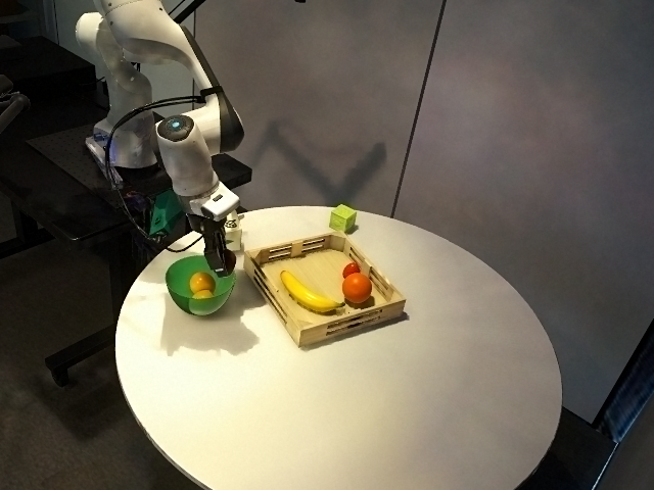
farthest of point (394, 104) and the orange fruit located at (355, 287): point (394, 104)
camera depth of the yellow orange peach located at (205, 281): 138 centimeters
closer to viewer the yellow banana located at (299, 295) vs the light green cube located at (345, 224): the yellow banana
depth diff point (360, 40) - point (123, 12): 114 centimeters
depth to point (339, 348): 135 centimeters
farther object (point (465, 346) | point (13, 165)): point (13, 165)
